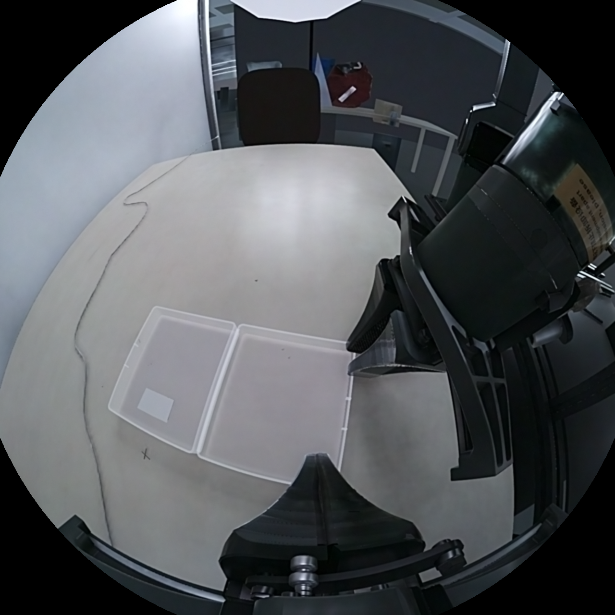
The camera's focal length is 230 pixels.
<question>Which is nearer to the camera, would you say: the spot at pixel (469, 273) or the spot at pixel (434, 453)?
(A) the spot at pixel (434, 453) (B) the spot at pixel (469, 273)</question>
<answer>B</answer>
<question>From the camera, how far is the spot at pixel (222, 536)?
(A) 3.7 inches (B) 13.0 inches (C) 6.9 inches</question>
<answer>A</answer>
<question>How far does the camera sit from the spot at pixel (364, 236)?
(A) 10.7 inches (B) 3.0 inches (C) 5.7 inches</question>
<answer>A</answer>
